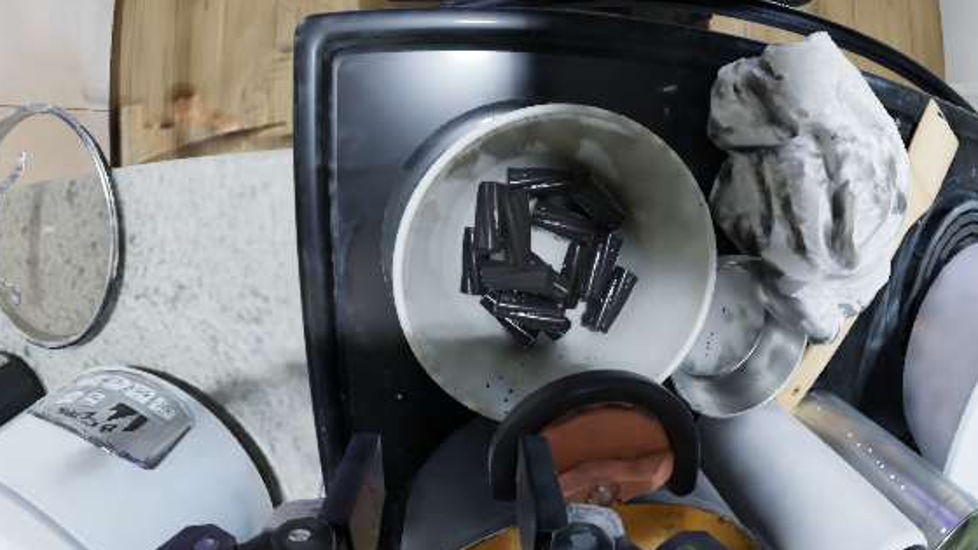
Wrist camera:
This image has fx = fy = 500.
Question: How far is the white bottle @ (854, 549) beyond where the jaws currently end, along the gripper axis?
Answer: Approximately 0.020 metres

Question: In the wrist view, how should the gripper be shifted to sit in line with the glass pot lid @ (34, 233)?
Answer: Left: 0.366 metres, up: 0.048 metres

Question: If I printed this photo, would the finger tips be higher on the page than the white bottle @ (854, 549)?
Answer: Yes

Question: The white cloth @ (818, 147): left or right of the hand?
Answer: Right

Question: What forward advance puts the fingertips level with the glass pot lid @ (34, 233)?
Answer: Approximately 0.204 metres

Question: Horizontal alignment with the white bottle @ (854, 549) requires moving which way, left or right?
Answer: Right

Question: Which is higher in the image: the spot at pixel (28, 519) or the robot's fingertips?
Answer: The robot's fingertips

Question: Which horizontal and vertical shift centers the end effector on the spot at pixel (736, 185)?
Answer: Right: 0.173 metres, up: 0.070 metres

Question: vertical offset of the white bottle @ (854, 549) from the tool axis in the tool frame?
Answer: Down: 0.086 metres

